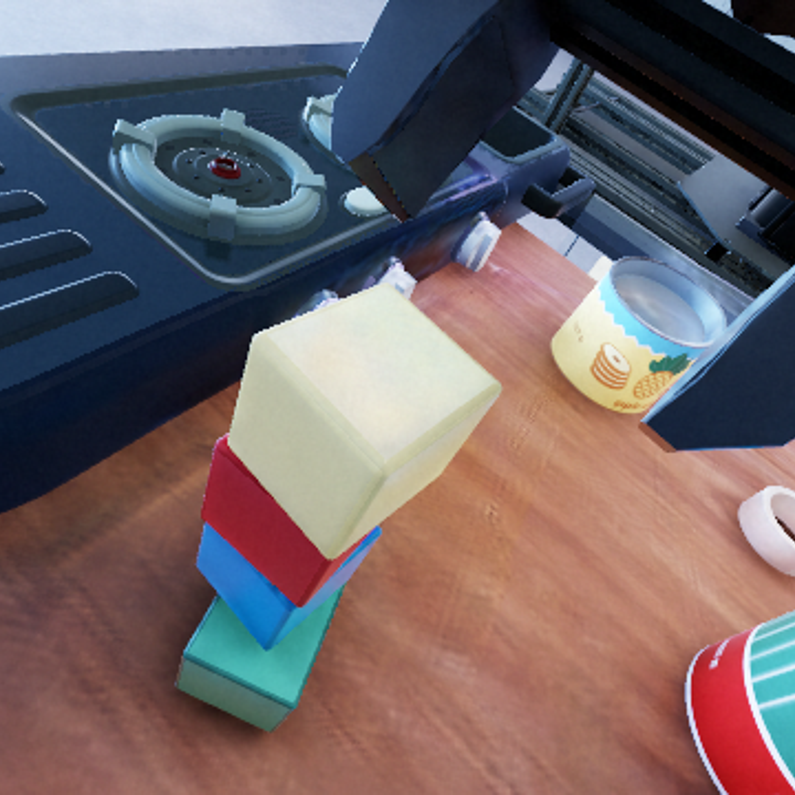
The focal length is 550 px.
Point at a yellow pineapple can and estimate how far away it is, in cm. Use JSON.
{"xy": [615, 365], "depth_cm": 27.8}
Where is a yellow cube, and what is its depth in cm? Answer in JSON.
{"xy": [396, 387], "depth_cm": 8.3}
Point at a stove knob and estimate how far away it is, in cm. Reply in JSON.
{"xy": [482, 239], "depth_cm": 31.7}
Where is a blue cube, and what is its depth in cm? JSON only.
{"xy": [255, 601], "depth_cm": 12.5}
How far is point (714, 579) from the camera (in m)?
0.245
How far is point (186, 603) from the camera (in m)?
0.164
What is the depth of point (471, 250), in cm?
31.6
